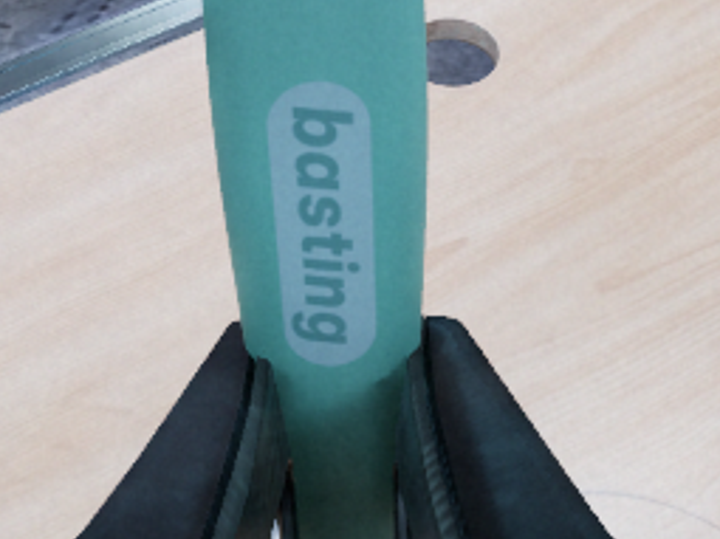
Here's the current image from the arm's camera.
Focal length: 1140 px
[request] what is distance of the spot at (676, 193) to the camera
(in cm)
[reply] 54.1cm
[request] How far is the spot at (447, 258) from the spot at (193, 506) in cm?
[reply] 45.5cm
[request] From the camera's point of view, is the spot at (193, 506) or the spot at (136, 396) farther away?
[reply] the spot at (136, 396)
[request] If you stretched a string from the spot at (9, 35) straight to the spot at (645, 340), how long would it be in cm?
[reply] 114.4cm
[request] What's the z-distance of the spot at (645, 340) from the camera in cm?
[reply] 49.7cm
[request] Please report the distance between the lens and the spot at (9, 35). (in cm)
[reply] 142.9cm
